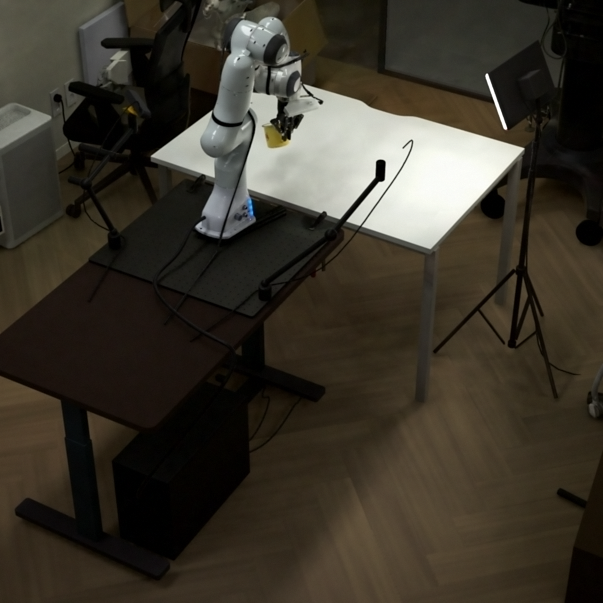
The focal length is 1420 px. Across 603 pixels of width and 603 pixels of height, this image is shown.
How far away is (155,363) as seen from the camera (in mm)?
4364

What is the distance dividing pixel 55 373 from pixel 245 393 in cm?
114.8

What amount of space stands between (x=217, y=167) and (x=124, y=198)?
1806 mm

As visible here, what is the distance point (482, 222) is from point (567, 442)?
146.2cm

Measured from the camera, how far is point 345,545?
4.792 meters

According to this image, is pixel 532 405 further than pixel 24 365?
Yes

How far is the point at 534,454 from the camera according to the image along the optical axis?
5.146 m

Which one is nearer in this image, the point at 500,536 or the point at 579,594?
the point at 579,594

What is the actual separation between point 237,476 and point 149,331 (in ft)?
2.407

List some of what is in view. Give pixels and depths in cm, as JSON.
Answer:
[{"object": "black chair", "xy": [163, 67], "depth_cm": 592.1}]

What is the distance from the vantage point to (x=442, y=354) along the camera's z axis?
220.80 inches

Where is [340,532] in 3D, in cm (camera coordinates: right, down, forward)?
(13.3, 78.9, 484.1)

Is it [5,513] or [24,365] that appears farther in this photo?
[5,513]

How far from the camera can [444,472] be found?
5074mm

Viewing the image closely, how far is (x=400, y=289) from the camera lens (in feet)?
19.532

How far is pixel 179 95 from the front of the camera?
20.100 feet

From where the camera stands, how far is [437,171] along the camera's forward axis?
532.9 centimetres

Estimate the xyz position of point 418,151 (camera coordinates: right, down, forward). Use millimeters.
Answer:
(450, -575, 5445)
